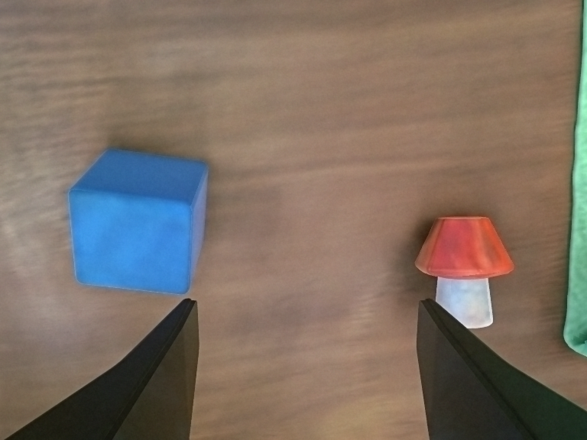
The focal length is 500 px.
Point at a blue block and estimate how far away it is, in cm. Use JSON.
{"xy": [130, 214], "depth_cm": 12.5}
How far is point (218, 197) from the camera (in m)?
0.158
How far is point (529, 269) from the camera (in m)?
0.172
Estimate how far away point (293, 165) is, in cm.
15.3
